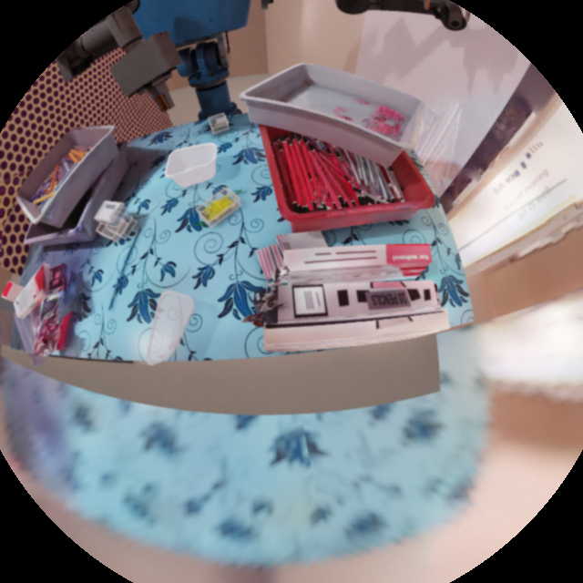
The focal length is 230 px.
Question: What is the depth value of pixel [150, 80] in centimeters?
Answer: 23.3 centimetres from the camera.

Question: What is the depth value of the box @ [369, 300] in centimeters?
Answer: 24.7 centimetres from the camera.

Question: What is the depth value of the grey organizer tray @ [97, 134] in centimeters?
Answer: 30.1 centimetres from the camera.

Question: What is the depth value of pixel [396, 109] in centimeters?
Answer: 35.9 centimetres from the camera.

Question: What is the depth value of pixel [153, 77] in centimeters?
Answer: 22.5 centimetres from the camera.

Question: What is the depth value of pixel [54, 201] in centimeters?
Answer: 23.7 centimetres from the camera.

